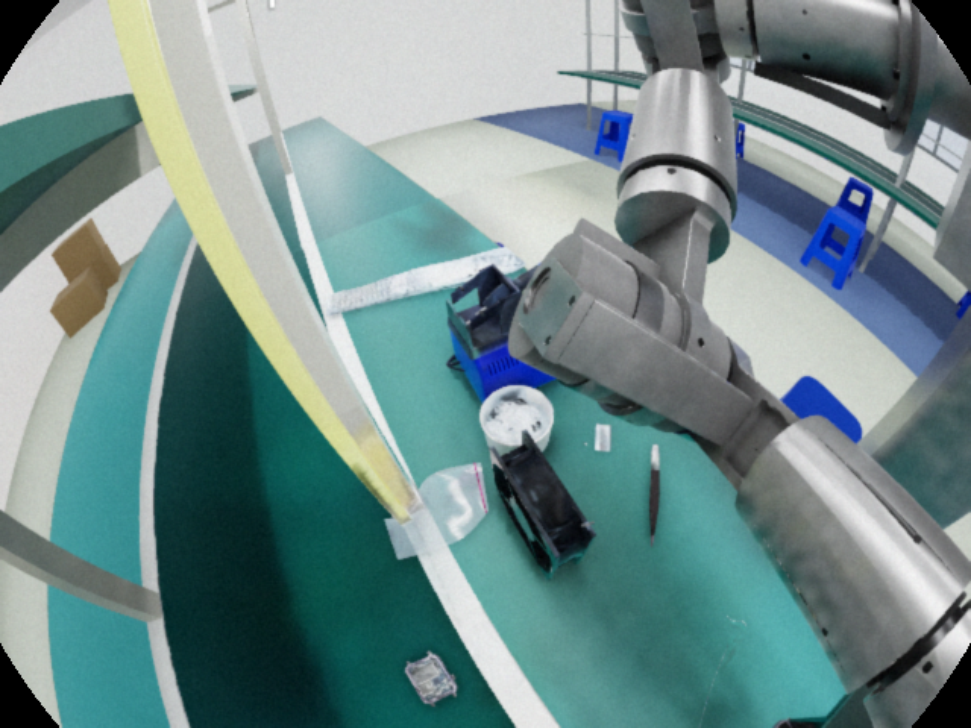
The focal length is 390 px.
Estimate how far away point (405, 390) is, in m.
0.559
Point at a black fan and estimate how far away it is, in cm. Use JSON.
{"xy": [566, 531], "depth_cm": 30.7}
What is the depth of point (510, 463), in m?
0.345
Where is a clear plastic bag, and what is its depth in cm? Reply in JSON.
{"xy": [455, 492], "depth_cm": 43.8}
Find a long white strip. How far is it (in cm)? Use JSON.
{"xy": [358, 299], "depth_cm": 69.9}
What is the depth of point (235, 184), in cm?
13.6
